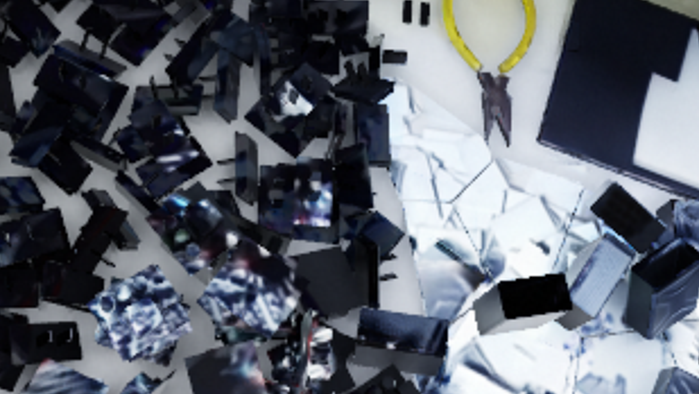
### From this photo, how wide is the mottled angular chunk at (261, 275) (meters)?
roughly 0.044 m

